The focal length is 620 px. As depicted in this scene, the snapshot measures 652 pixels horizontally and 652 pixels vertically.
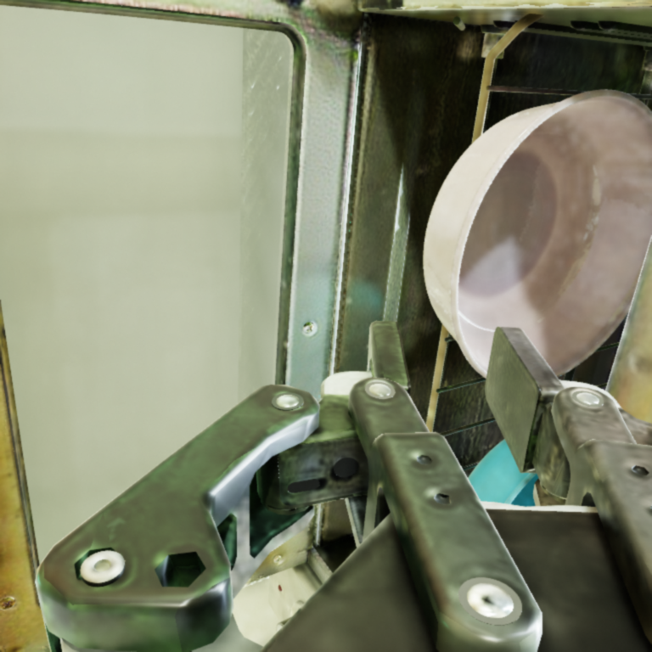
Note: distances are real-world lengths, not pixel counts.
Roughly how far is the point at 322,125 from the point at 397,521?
24.0 cm

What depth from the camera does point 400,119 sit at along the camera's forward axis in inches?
12.24

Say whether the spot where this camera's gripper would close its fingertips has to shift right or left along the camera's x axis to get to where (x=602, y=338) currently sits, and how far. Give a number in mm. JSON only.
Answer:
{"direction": "right", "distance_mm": 90}

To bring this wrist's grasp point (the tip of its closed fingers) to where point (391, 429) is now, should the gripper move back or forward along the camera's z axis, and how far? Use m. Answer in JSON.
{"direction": "back", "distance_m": 0.060}

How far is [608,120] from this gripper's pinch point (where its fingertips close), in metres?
0.137

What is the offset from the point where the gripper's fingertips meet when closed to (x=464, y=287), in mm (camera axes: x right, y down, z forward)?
(29, -25, 98)

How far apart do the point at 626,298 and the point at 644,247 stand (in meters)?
0.023

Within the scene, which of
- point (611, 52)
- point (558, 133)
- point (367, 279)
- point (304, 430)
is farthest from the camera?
point (611, 52)

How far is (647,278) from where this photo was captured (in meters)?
0.179

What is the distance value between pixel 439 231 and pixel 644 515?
0.151m

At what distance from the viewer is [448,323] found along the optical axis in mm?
233

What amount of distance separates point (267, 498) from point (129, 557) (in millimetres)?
44

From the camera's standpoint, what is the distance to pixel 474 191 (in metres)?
0.207

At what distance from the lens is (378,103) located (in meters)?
0.301

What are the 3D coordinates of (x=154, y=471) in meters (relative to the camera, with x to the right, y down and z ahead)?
(-0.027, 0.022, 0.095)

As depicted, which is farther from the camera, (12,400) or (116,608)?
(12,400)

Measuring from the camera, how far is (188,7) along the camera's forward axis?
24.4cm

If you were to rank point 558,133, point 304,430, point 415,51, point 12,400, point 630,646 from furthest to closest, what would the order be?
point 415,51, point 12,400, point 558,133, point 304,430, point 630,646

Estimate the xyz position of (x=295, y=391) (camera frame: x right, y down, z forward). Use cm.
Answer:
(-0.6, 1.3, 12.0)

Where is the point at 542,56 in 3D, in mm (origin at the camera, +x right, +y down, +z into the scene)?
(120, -149, 342)

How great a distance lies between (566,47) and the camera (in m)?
0.348

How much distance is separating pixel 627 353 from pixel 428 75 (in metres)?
0.187

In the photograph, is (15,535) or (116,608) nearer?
(116,608)

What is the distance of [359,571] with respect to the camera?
8.2 centimetres

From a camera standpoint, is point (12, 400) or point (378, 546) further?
point (12, 400)

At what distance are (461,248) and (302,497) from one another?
4.57 inches

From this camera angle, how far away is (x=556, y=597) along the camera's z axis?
3.13 inches
